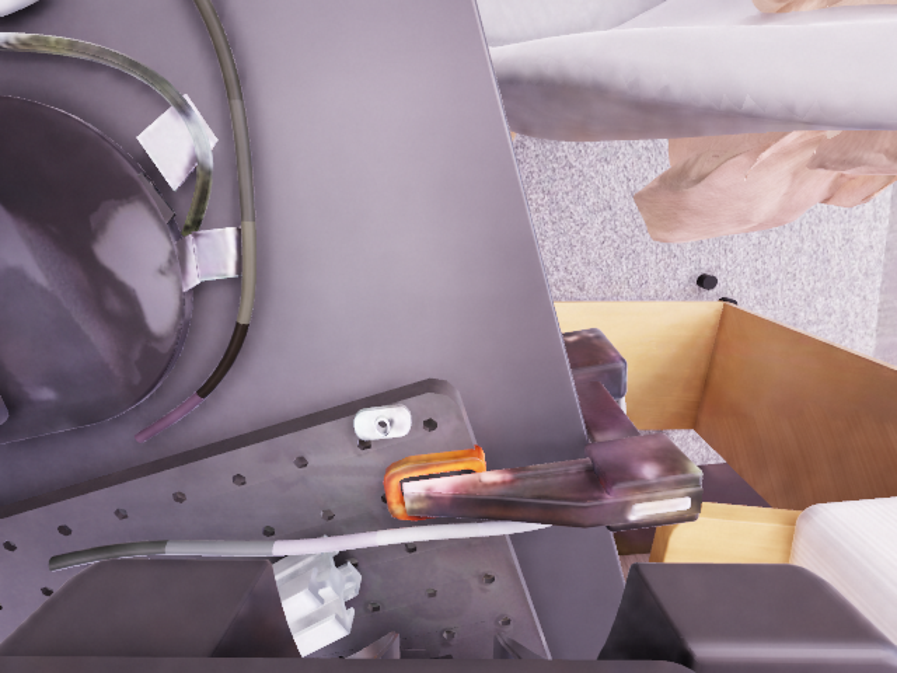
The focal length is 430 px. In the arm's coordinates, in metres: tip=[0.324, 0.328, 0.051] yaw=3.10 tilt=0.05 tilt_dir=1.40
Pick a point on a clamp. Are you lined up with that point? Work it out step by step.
Clamp: pixel (606, 487)
Going straight down, the gripper lands at: (447, 545)
Error right in the image ≈ 0.049 m
Error up in the image ≈ 0.047 m
Image right, in the arm's axes = (cos(yaw), sin(yaw)) = (cos(3.10), sin(3.10)) = (-0.999, 0.042)
Image up, in the arm's axes = (-sin(yaw), cos(yaw)) = (-0.042, -0.999)
Move = error right · image right + error up · image up = 0.049 · (-0.999, 0.042) + 0.047 · (-0.042, -0.999) = (-0.051, -0.045) m
Goal = tip + move = (0.324, 0.328) + (-0.051, -0.045) = (0.273, 0.283) m
Length of the move = √((-0.051)² + (-0.045)²) = 0.068 m
Lined up (within 0.02 m)? 0.068 ≥ 0.02, so no
